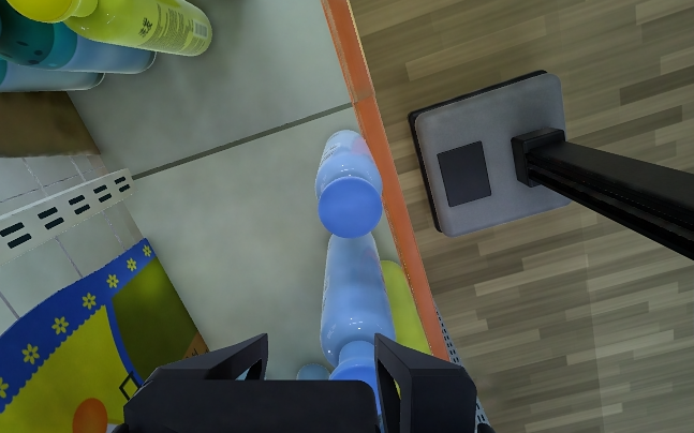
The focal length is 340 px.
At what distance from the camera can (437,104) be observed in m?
1.166

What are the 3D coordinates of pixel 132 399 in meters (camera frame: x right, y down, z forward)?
(-0.061, 0.051, 0.097)

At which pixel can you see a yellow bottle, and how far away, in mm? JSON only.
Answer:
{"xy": [136, 4], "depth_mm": 207}

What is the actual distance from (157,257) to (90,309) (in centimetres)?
11.6

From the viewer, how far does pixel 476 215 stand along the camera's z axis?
1220 mm

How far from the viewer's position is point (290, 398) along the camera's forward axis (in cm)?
10.0

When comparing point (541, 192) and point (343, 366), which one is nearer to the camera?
point (343, 366)

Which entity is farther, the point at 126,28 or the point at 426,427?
the point at 126,28

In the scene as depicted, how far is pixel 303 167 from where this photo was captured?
0.391 m

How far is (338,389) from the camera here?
0.102 meters

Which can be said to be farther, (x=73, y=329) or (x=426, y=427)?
(x=73, y=329)

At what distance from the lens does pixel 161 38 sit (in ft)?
0.821

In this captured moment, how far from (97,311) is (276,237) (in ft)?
0.634

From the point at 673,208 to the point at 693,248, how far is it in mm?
74

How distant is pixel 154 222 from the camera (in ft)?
1.358

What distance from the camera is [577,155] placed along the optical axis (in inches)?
35.26

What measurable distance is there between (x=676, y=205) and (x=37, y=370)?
2.925 ft

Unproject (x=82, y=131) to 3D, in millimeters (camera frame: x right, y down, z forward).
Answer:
(-297, -97, 363)
